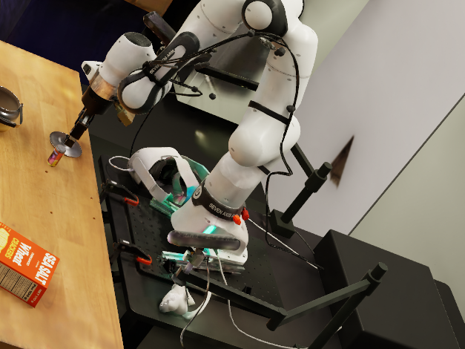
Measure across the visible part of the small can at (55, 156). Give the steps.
Physical span ≈ 6.1 cm
Edges: (49, 165), (63, 146)
Apparent span = sqrt((63 - 49)^2 + (165 - 146)^2) = 24 px
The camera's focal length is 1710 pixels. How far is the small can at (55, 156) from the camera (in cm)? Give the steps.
Distance from the camera = focal length * physical span / apparent span = 1710 * 6.1 / 24 = 434.6 cm
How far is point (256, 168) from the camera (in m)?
4.231
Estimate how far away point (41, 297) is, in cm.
390.1
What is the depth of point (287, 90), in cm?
408.2
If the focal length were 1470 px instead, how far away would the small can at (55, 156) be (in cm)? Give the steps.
Distance from the camera = focal length * physical span / apparent span = 1470 * 6.1 / 24 = 373.6 cm
